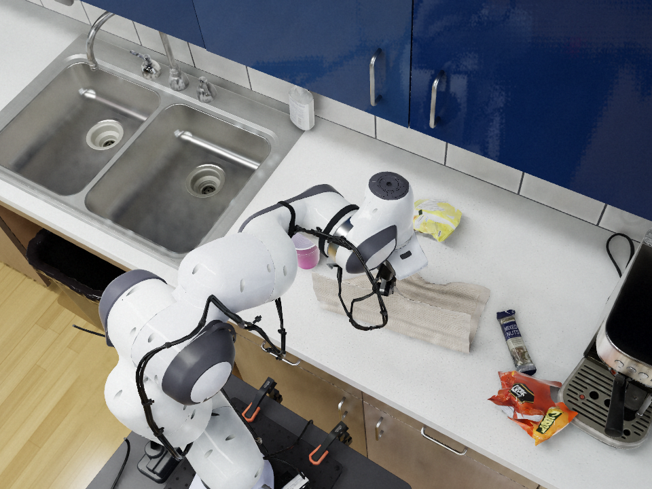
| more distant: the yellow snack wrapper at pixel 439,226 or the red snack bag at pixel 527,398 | The yellow snack wrapper |
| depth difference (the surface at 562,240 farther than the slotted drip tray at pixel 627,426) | 0.29 m |
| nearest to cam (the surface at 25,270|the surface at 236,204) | The surface at 236,204 |
